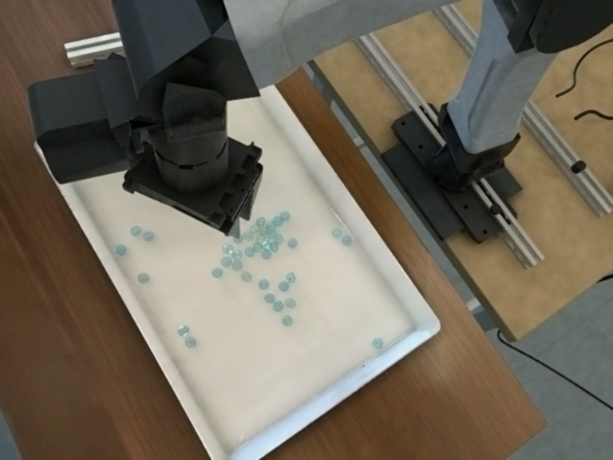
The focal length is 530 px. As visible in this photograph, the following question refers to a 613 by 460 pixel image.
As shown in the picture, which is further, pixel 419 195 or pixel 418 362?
pixel 419 195

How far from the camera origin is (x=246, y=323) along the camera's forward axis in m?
0.544

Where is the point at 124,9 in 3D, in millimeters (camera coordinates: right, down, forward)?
(-98, -118, 287)

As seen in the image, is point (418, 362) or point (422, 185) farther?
point (422, 185)

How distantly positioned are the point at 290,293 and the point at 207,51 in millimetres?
325

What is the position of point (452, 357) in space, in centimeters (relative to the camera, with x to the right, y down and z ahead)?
(15.4, 13.4, 56.2)

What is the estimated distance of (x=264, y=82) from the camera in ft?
1.014

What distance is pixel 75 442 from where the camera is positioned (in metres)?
0.492

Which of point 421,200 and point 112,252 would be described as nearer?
point 112,252

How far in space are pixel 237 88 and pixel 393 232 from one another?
0.335 metres

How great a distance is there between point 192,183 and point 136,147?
6.8 centimetres

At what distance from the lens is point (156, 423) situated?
506 mm

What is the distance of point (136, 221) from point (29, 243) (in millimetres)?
108

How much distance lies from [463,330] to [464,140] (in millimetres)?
201

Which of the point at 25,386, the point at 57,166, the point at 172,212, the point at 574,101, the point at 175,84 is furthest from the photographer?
the point at 574,101

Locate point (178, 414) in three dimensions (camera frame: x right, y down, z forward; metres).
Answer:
(-0.123, 0.177, 0.511)

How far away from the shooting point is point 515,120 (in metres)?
0.529

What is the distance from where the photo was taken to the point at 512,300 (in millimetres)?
677

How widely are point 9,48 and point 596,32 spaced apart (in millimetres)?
598

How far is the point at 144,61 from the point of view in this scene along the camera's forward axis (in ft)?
0.903

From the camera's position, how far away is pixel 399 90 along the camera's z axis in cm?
73.4

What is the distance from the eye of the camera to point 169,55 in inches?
10.72

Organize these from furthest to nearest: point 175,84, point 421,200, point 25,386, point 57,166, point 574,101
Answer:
point 574,101 > point 421,200 > point 25,386 > point 57,166 > point 175,84
